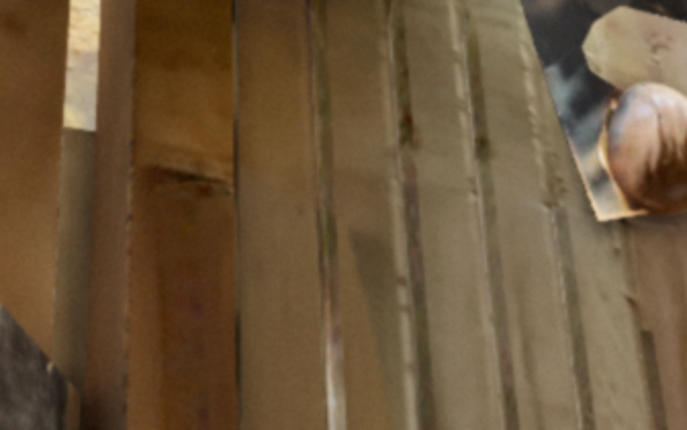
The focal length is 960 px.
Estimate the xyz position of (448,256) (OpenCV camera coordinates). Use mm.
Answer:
(32, 13, 307)

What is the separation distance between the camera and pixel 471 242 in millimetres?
313

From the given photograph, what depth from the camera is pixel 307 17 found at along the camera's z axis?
307mm

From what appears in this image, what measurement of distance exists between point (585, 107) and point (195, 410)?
190 mm

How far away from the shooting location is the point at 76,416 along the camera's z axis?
0.866 ft

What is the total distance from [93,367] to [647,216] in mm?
204

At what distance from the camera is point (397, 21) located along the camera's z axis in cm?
32.8

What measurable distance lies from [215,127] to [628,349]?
159 millimetres

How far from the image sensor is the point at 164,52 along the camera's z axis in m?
0.272

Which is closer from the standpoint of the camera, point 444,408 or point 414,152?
point 444,408

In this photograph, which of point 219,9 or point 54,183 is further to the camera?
point 219,9

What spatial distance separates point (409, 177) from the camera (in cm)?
31.0

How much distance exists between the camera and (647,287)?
345 mm

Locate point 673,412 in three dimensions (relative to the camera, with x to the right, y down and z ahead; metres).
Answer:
(0.107, 0.065, 0.334)

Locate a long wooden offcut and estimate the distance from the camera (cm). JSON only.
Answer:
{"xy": [146, 304], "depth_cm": 24.6}

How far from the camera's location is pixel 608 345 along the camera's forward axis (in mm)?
329

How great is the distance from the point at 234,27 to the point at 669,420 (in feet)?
0.627
